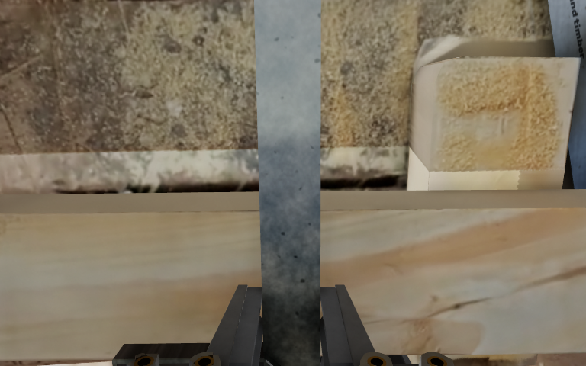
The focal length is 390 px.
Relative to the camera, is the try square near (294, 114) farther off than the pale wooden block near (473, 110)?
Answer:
No
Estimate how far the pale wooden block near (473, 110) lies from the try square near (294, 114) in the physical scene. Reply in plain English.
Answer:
Measured in 3D, the distance from the try square near (294, 114) to the pale wooden block near (473, 110) is 6.2 in.
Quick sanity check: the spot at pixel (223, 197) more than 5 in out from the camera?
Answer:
Yes
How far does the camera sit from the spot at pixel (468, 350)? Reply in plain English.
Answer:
The depth of the spot at pixel (468, 350) is 9.8 in.
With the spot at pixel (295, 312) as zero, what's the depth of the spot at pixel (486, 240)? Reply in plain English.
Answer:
Along the depth axis, the spot at pixel (486, 240) lies beyond the spot at pixel (295, 312) by 1.9 in.
